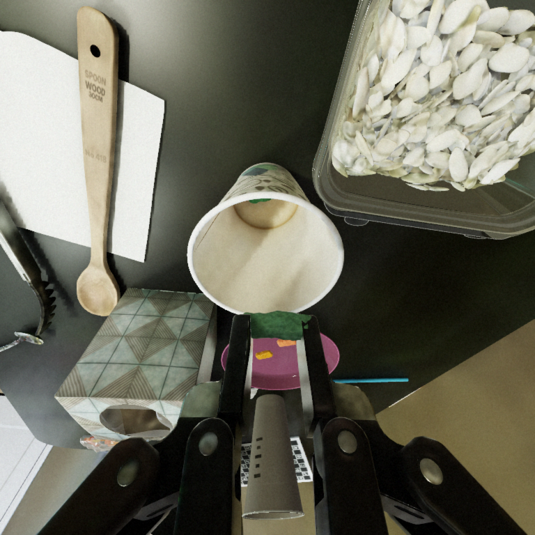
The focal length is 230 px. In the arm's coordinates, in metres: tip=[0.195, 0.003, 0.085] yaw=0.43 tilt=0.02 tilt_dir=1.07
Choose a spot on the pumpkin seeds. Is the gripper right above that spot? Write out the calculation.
Pumpkin seeds: at (466, 80)
Going straight down, the gripper lands at: (268, 200)
Gap right in the picture ≈ 0.126 m
Gap up in the picture ≈ 0.087 m
Picture right, in the arm's axes = (cos(yaw), sin(yaw)) = (cos(0.43), sin(0.43)) = (0.909, 0.417)
Picture up, in the arm's axes = (-sin(yaw), cos(yaw)) = (-0.417, 0.909)
Move = gap right × picture right + gap up × picture up = 0.126 × (0.909, 0.417) + 0.087 × (-0.417, 0.909) = (0.078, 0.132) m
Goal = tip + move = (0.195, 0.003) + (0.078, 0.132) = (0.273, 0.135) m
Distance to move = √(0.078² + 0.132²) = 0.153 m
Lined up (within 0.02 m)? 0.153 ≥ 0.02, so no
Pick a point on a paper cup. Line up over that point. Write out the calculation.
Paper cup: at (276, 275)
Going straight down, the gripper lands at: (268, 200)
Gap right in the picture ≈ 0.005 m
Gap up in the picture ≈ -0.037 m
Picture right, in the arm's axes = (cos(yaw), sin(yaw)) = (cos(0.43), sin(0.43)) = (0.909, 0.417)
Picture up, in the arm's axes = (-sin(yaw), cos(yaw)) = (-0.417, 0.909)
Move = gap right × picture right + gap up × picture up = 0.005 × (0.909, 0.417) + (-0.037) × (-0.417, 0.909) = (0.020, -0.032) m
Goal = tip + move = (0.195, 0.003) + (0.020, -0.032) = (0.215, -0.029) m
Distance to move = √(0.020² + (-0.032)²) = 0.038 m
Lined up already (within 0.02 m)? 0.038 ≥ 0.02, so no
